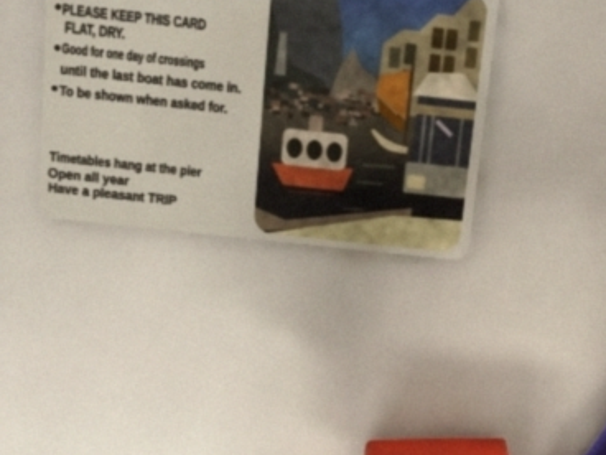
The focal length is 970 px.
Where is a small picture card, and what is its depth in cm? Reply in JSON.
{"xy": [205, 112], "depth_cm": 18.9}
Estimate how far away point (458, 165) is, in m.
0.191
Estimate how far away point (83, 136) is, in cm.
19.0
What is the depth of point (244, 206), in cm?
19.3
